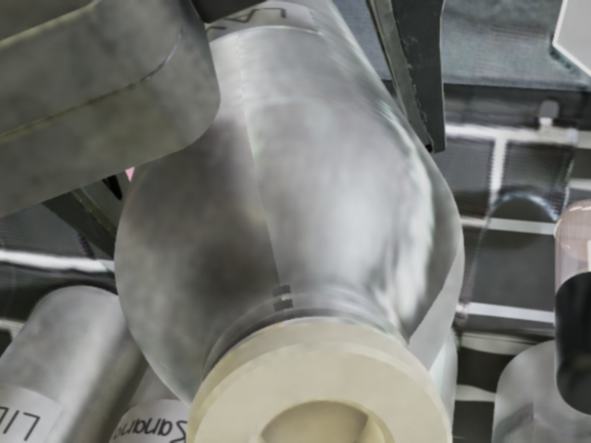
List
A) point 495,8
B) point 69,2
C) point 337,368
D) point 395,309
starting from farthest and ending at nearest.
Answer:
point 495,8
point 395,309
point 337,368
point 69,2

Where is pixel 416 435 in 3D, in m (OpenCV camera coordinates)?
(0.015, 0.027, 0.120)

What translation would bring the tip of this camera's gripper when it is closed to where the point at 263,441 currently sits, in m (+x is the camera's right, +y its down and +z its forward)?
(-0.004, -0.006, 0.034)

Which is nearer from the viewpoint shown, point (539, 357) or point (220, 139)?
point (220, 139)

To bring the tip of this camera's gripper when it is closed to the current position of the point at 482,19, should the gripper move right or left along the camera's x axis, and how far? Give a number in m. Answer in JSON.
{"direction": "right", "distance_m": 0.063}

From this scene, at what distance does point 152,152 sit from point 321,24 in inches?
5.35

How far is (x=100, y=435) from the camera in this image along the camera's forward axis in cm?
36.7

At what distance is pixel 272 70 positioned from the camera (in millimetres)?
175

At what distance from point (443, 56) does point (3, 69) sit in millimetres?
258

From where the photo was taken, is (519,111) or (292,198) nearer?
(292,198)

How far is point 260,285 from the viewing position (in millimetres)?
134

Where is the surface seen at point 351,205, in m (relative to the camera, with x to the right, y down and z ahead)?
(0.008, -0.002, 0.142)

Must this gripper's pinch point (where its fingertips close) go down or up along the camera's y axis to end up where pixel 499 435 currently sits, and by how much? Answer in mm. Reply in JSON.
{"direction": "down", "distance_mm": 44}

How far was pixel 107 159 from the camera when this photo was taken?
0.10 metres

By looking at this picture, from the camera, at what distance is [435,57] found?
174mm

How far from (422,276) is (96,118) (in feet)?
0.22

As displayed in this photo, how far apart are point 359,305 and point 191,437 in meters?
0.03

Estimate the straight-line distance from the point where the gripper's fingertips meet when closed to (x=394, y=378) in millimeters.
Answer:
28

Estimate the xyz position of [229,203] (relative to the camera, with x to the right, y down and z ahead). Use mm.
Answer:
(-10, -3, 143)

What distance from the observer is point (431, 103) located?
183 millimetres

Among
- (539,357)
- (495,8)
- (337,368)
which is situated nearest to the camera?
(337,368)

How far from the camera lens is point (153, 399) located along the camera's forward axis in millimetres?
352

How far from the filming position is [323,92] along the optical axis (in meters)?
0.16

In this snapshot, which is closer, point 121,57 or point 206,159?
point 121,57

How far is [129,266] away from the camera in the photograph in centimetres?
15.6

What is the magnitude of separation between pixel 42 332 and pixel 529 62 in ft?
0.72
